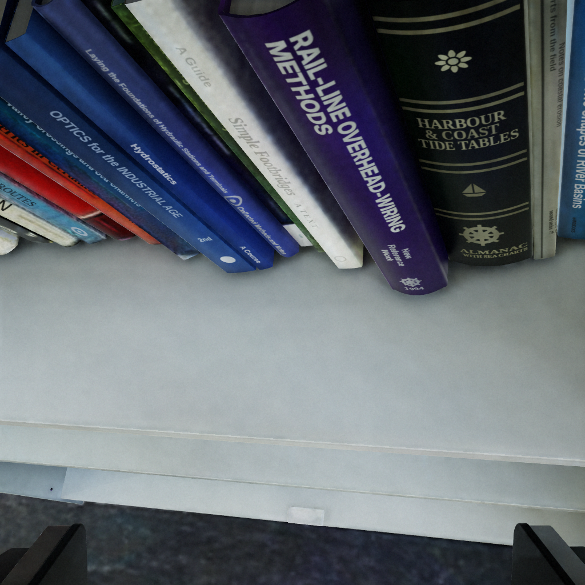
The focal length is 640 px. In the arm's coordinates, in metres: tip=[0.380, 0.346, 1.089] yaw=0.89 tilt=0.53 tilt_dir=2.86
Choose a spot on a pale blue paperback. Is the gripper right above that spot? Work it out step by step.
Pale blue paperback: pixel (73, 224)
Going straight down, the gripper lands at: (431, 556)
Error right in the image ≈ -0.215 m
Error up in the image ≈ 0.222 m
Image right, in the arm's axes = (cos(yaw), sin(yaw)) = (cos(0.89), sin(0.89)) = (0.629, 0.777)
Image up, in the arm's axes = (-sin(yaw), cos(yaw)) = (-0.777, 0.629)
Move = error right × image right + error up × image up = -0.215 × (0.629, 0.777) + 0.222 × (-0.777, 0.629) = (-0.308, -0.027) m
Goal = tip + move = (0.380, 0.346) + (-0.308, -0.027) = (0.072, 0.319) m
Length of the move = √((-0.308)² + (-0.027)²) = 0.309 m
Lined up (within 0.02 m)? 0.309 ≥ 0.02, so no
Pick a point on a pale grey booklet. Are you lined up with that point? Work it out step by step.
Pale grey booklet: pixel (553, 22)
Going straight down, the gripper lands at: (431, 556)
Error right in the image ≈ 0.086 m
Error up in the image ≈ 0.177 m
Image right, in the arm's axes = (cos(yaw), sin(yaw)) = (cos(0.89), sin(0.89)) = (0.629, 0.777)
Image up, in the arm's axes = (-sin(yaw), cos(yaw)) = (-0.777, 0.629)
Move = error right × image right + error up × image up = 0.086 × (0.629, 0.777) + 0.177 × (-0.777, 0.629) = (-0.083, 0.178) m
Goal = tip + move = (0.380, 0.346) + (-0.083, 0.178) = (0.297, 0.524) m
Length of the move = √((-0.083)² + 0.178²) = 0.196 m
Lined up (within 0.02 m)? 0.196 ≥ 0.02, so no
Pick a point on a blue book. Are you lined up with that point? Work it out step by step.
Blue book: pixel (85, 32)
Going straight down, the gripper lands at: (431, 556)
Error right in the image ≈ -0.097 m
Error up in the image ≈ 0.197 m
Image right, in the arm's axes = (cos(yaw), sin(yaw)) = (cos(0.89), sin(0.89)) = (0.629, 0.777)
Image up, in the arm's axes = (-sin(yaw), cos(yaw)) = (-0.777, 0.629)
Move = error right × image right + error up × image up = -0.097 × (0.629, 0.777) + 0.197 × (-0.777, 0.629) = (-0.214, 0.049) m
Goal = tip + move = (0.380, 0.346) + (-0.214, 0.049) = (0.166, 0.395) m
Length of the move = √((-0.214)² + 0.049²) = 0.220 m
Lined up (within 0.02 m)? 0.220 ≥ 0.02, so no
